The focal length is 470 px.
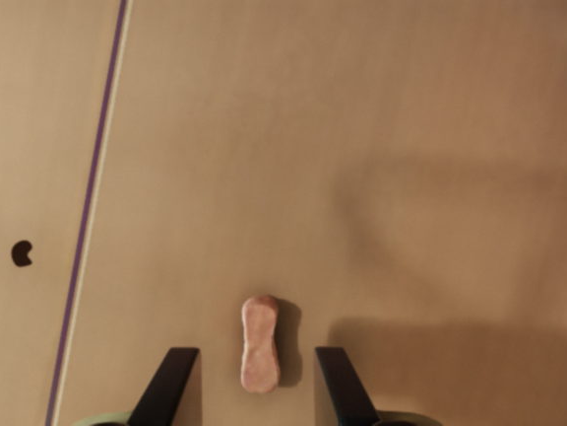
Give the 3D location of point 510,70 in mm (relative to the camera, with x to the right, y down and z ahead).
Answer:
(67, -42, 144)

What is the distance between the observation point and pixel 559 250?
0.488ft

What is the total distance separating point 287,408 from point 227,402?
0.062ft

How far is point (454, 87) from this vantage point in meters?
0.144

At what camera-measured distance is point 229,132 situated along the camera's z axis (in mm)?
142

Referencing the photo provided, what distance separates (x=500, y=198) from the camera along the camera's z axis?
5.77 inches

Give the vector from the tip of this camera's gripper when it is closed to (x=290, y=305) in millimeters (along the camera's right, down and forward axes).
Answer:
(8, -12, 35)

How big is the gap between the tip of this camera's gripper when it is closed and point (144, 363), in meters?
0.051

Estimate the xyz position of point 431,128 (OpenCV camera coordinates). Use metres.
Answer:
(0.044, -0.025, 0.144)

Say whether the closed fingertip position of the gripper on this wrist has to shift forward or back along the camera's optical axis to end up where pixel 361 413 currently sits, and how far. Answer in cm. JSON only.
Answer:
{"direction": "back", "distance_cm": 3.3}

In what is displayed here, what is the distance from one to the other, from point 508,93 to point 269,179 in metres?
0.076

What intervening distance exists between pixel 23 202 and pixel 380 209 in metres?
0.109

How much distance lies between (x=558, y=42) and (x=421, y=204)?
62 mm

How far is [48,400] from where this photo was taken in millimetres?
146

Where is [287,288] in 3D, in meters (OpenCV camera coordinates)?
(0.001, 0.023, 0.146)

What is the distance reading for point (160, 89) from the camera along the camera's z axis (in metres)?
0.140

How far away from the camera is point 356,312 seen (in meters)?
0.148

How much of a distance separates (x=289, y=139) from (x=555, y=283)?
0.093 metres

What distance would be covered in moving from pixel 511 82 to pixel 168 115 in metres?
0.103

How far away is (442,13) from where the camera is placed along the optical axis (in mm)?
142

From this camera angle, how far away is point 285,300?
147 millimetres

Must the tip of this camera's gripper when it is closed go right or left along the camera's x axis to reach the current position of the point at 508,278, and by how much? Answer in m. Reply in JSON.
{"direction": "right", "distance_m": 0.075}
